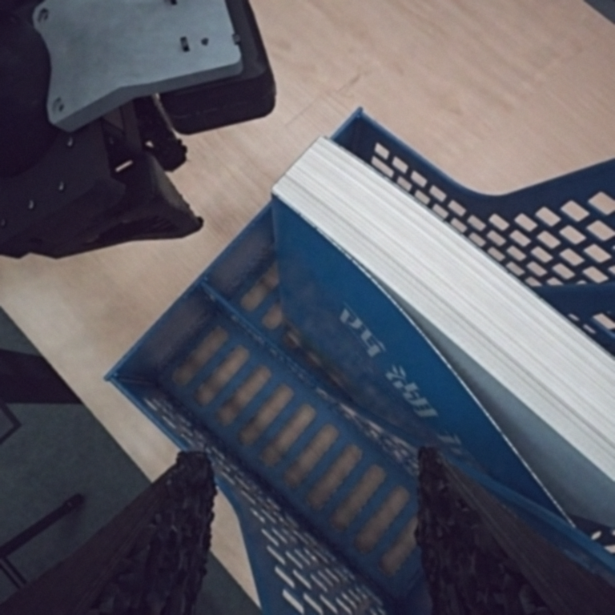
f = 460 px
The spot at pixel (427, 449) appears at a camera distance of three inches.
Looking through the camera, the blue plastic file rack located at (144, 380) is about fourteen inches away.
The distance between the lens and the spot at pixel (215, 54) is six inches.
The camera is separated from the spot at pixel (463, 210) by sixteen inches.
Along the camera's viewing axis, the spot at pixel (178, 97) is six inches out.
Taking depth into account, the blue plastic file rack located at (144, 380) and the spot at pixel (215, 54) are ten inches apart.
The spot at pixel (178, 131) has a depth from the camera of seven inches.
